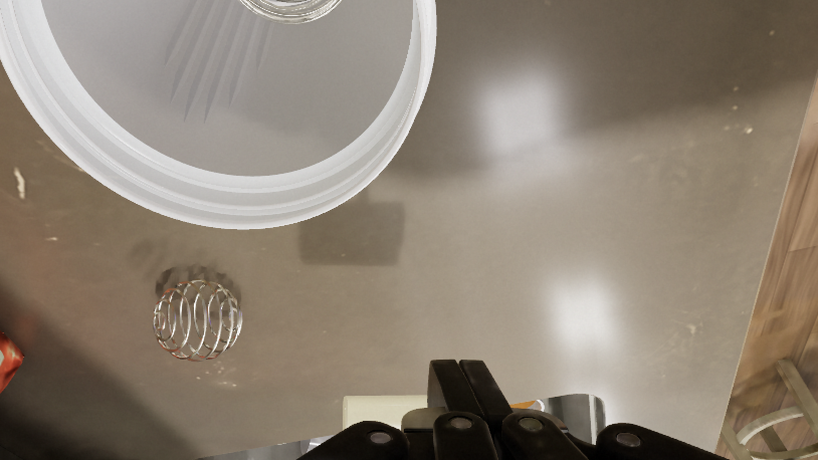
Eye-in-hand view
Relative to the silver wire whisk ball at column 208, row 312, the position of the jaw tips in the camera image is lower.
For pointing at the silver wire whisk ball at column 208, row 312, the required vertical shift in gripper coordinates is down.
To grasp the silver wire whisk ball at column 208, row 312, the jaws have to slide left.
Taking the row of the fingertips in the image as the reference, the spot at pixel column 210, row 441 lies below it.
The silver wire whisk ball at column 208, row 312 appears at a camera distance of 14.4in.
